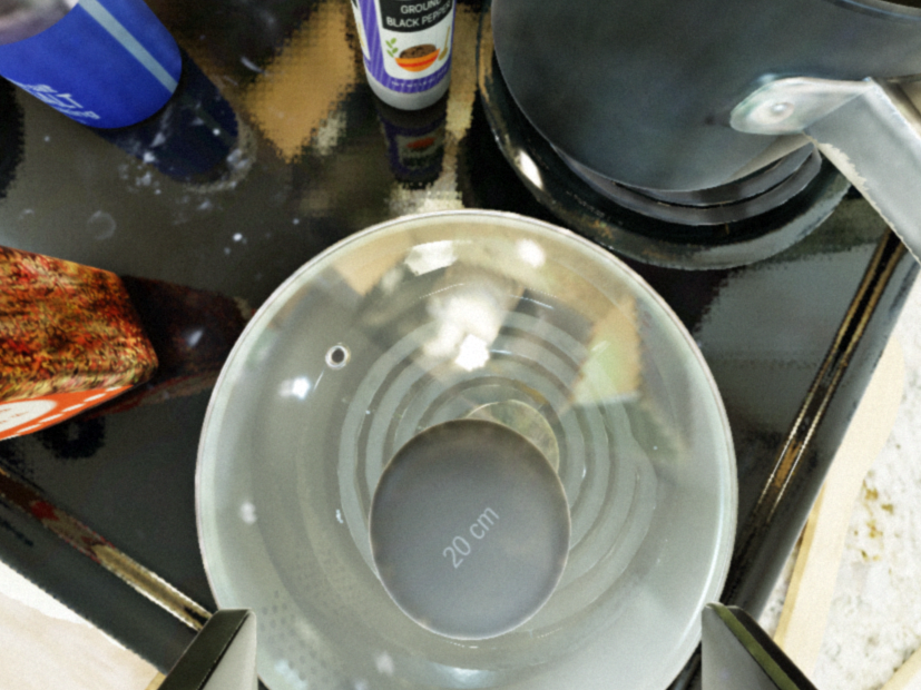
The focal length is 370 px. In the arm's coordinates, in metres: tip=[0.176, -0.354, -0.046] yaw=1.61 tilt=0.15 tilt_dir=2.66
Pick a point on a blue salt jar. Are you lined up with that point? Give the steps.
Blue salt jar: at (108, 71)
Where the gripper would land: (469, 558)
Gap right in the picture ~ -0.149 m
Gap up in the picture ~ 0.168 m
Picture right, in the arm's axes = (cos(yaw), sin(yaw)) = (cos(1.61), sin(1.61)) = (-0.039, 0.999)
Picture up, in the arm's axes = (-sin(yaw), cos(yaw)) = (-0.999, -0.039)
Move = gap right * picture right + gap up * picture up = -0.149 * (-0.039, 0.999) + 0.168 * (-0.999, -0.039) = (-0.162, -0.155) m
Goal = tip + move = (0.176, -0.354) + (-0.162, -0.155) = (0.014, -0.509) m
Distance to move = sqrt((-0.162)**2 + (-0.155)**2) = 0.224 m
Lined up (within 0.02 m)? 0.224 >= 0.02, so no
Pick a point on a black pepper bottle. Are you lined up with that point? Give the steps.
Black pepper bottle: at (403, 10)
Where the gripper would land: (469, 558)
Gap right in the picture ~ -0.020 m
Gap up in the picture ~ 0.175 m
Picture right, in the arm's axes = (cos(yaw), sin(yaw)) = (cos(1.61), sin(1.61)) = (-0.039, 0.999)
Picture up, in the arm's axes = (-sin(yaw), cos(yaw)) = (-0.999, -0.039)
Move = gap right * picture right + gap up * picture up = -0.020 * (-0.039, 0.999) + 0.175 * (-0.999, -0.039) = (-0.174, -0.027) m
Goal = tip + move = (0.176, -0.354) + (-0.174, -0.027) = (0.002, -0.381) m
Distance to move = sqrt((-0.174)**2 + (-0.027)**2) = 0.176 m
Lined up (within 0.02 m)? 0.176 >= 0.02, so no
